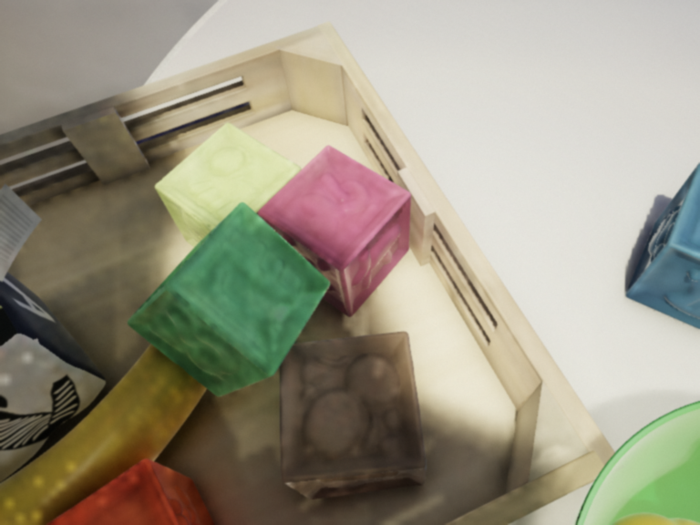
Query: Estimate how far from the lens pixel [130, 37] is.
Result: 890 mm
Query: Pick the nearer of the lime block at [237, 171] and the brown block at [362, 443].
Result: the brown block
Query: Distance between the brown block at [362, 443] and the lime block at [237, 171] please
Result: 147 mm
